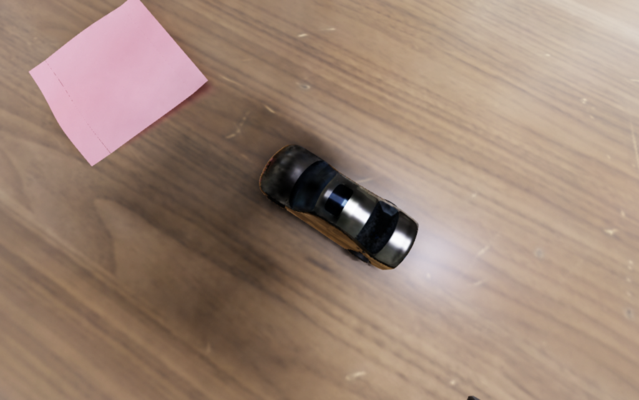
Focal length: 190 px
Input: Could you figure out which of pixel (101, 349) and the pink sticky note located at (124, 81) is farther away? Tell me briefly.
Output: The more distant is the pink sticky note located at (124, 81).
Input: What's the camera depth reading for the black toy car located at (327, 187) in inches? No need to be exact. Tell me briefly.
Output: Depth: 3 in.
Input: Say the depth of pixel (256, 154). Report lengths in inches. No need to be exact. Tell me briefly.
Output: Depth: 4 in.
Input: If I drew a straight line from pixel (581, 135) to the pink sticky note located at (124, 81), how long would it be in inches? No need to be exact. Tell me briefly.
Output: Best guess: 10 in.
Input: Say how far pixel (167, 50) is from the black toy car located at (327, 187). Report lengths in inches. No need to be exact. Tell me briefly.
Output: Somewhere around 5 in.
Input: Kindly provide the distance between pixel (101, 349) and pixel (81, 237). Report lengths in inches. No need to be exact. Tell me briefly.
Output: It's about 2 in.
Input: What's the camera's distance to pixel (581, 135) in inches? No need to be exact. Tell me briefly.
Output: It's 4 in away.
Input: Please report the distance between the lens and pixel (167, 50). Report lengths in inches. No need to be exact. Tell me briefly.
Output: I'd say 4 in.
